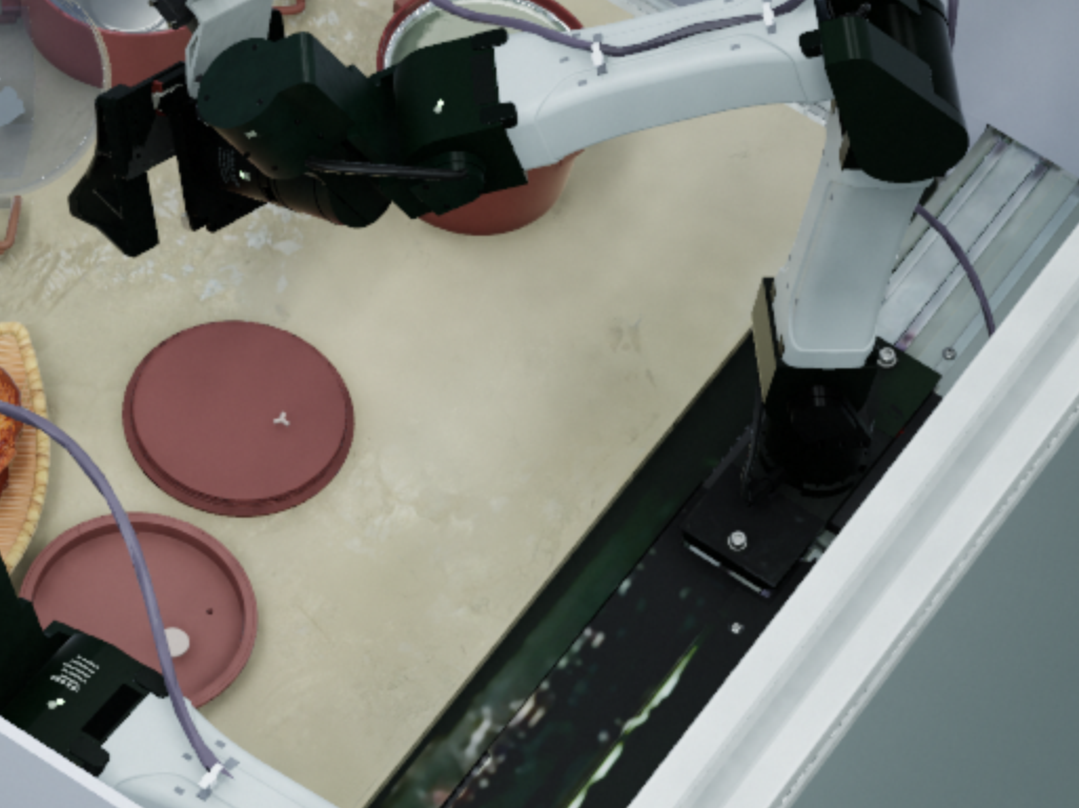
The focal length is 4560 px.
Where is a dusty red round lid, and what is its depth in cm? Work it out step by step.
Position in the image: (274, 396)
Edges: (121, 418), (355, 418)
Span in pixels = 355 - 121 = 234 px
True span ~ 14.5 cm
Distance from the camera = focal length * true span / span in pixels = 4560 * 14.5 / 234 = 282.6 cm
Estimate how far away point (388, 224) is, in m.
2.92
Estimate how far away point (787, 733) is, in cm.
159.1
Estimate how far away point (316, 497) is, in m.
2.81
